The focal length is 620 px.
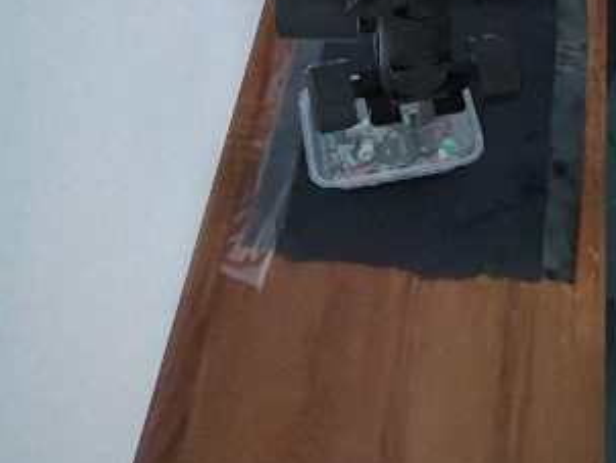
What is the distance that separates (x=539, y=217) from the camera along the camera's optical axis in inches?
23.28

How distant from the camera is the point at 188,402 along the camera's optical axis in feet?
1.96

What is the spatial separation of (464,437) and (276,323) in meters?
0.20

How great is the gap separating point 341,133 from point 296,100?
7.3 centimetres

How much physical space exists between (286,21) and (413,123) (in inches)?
9.47

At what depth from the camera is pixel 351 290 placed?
603 millimetres

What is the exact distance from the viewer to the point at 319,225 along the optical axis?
0.63 meters

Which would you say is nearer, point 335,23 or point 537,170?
point 335,23

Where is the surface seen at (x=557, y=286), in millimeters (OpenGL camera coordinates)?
(234, -51, -565)

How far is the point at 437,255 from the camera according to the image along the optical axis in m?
0.60

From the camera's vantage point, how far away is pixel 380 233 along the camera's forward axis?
61.7cm

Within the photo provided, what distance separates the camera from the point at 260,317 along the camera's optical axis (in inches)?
24.06

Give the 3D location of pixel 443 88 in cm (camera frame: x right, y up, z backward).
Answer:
(11.5, 12.1, -50.8)

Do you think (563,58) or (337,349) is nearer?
(337,349)

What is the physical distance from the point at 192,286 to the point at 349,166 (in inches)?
7.87

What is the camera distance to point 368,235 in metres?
0.62

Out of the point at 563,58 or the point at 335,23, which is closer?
the point at 335,23
